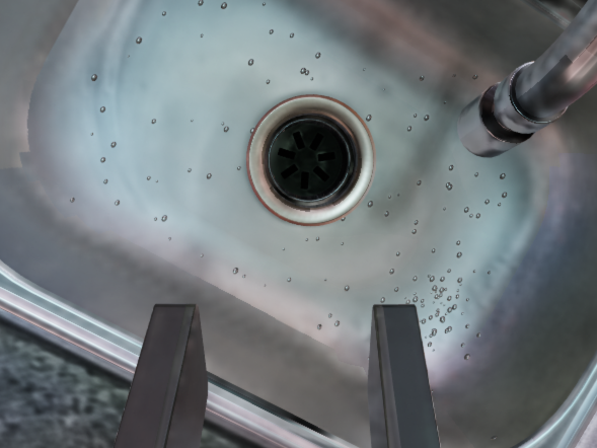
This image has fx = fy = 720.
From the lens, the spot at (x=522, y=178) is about 63.6 centimetres away.
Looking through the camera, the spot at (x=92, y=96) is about 58.9 centimetres away.
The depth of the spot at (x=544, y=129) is 61.7 centimetres.
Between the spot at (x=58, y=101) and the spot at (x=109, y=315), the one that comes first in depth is the spot at (x=109, y=315).
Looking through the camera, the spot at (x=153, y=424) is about 9.3 centimetres away.
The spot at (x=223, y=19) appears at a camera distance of 60.1 centimetres.
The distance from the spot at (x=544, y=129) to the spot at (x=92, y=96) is 38.1 centimetres.
